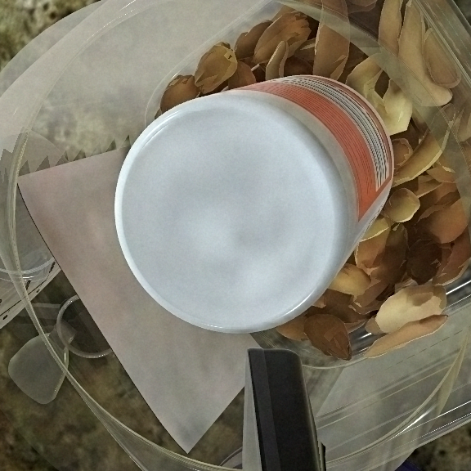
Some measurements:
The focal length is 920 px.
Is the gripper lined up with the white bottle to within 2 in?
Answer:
yes
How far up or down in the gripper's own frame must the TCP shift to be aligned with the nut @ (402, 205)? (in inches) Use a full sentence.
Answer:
For the arm to point straight at the nut @ (402, 205), its up/down shift in the gripper's own frame is 1.0 in down.
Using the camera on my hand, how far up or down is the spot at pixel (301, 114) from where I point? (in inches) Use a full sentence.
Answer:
In the eye-in-hand camera, the up/down gap between the gripper's aim and the spot at pixel (301, 114) is 1.0 in up.
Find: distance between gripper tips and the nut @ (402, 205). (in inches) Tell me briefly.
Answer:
Straight-line range from the fingertips to the nut @ (402, 205): 6.7 in.
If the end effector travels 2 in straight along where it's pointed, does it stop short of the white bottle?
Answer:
yes
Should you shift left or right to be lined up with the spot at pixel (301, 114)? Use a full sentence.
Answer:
With respect to the fingers, the spot at pixel (301, 114) is located on the right.
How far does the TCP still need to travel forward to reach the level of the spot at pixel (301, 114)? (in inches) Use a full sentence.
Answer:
Measured along the approach axis, the fingertips are short of the spot at pixel (301, 114) by 2.7 in.
